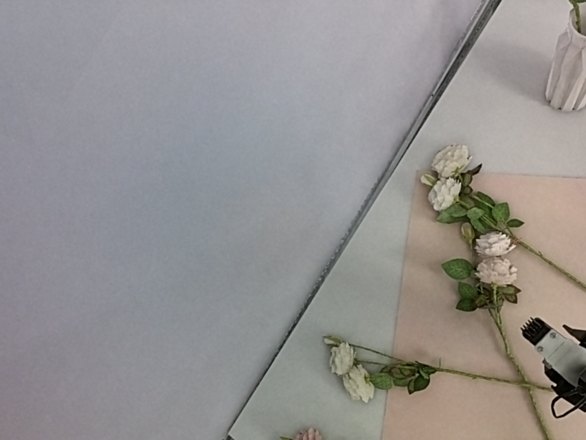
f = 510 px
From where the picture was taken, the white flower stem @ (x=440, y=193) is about 93.4 cm away.
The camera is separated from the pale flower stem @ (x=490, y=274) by 86.2 cm.
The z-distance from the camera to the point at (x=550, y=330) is 69.2 cm.
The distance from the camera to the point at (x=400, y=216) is 100.9 cm.
